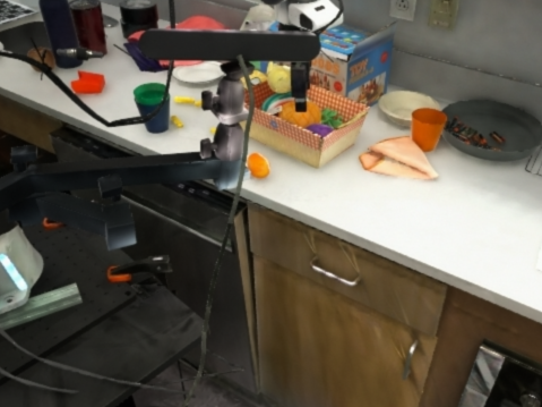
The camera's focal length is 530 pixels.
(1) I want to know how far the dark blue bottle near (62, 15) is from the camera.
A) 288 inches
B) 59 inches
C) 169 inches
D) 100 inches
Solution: B) 59 inches
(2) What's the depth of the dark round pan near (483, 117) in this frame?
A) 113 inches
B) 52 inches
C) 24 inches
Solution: B) 52 inches
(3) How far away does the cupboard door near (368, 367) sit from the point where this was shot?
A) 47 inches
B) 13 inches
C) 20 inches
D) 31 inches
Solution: A) 47 inches
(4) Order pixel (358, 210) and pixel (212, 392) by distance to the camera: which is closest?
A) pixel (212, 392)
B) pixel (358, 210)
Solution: B) pixel (358, 210)
